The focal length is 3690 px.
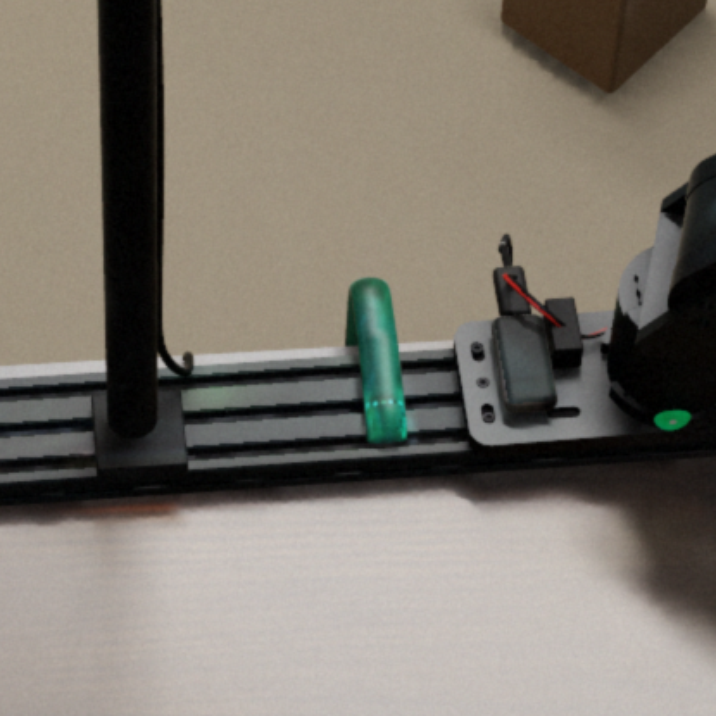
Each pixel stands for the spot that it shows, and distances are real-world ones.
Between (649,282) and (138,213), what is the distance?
0.248 m

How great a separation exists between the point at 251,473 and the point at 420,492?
80mm

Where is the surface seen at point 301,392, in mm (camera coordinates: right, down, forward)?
(-27, 16, 1729)

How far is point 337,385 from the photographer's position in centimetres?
173.2

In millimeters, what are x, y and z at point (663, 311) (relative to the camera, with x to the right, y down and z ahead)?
(137, -21, 1661)

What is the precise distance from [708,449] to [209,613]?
0.249 meters

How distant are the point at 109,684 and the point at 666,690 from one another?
251 mm

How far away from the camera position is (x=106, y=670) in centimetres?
166.4

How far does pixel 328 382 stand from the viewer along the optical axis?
1.733 meters

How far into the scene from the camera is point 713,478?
1735mm

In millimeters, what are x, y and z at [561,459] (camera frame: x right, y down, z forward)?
(95, 48, 1729)

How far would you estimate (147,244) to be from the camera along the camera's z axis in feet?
5.215

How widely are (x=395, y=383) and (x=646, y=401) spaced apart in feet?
0.380

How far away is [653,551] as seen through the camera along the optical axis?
1711mm

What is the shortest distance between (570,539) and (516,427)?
58 mm

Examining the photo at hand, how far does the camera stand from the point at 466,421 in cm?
171.5

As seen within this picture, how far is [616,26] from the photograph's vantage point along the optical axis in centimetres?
273.8

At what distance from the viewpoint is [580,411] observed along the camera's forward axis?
171.7 cm
